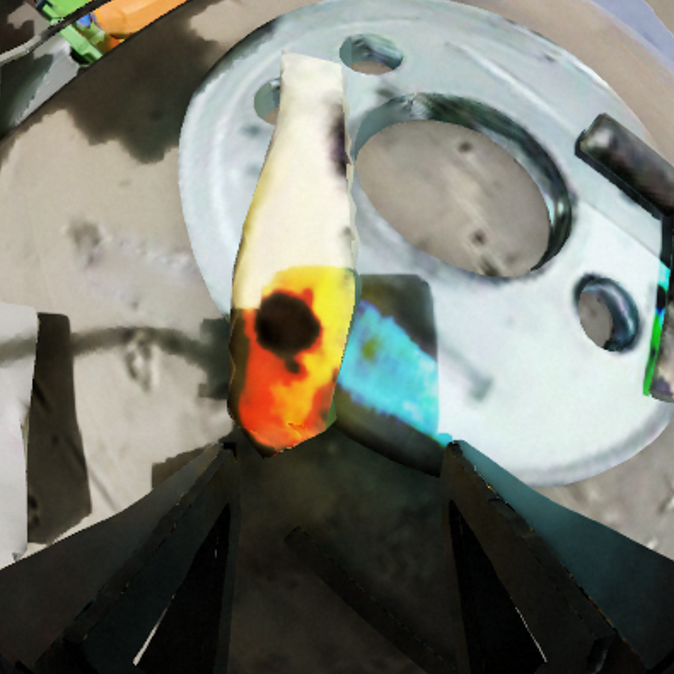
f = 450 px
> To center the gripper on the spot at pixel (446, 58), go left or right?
right
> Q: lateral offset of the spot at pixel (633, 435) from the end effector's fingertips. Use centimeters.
right: 8.5 cm
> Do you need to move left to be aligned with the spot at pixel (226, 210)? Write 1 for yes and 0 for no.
1
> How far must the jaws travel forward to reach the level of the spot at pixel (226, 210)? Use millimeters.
51 mm
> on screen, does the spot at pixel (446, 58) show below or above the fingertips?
above
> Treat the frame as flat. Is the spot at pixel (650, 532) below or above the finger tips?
below
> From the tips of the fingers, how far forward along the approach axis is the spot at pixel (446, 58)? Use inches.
3.6 in
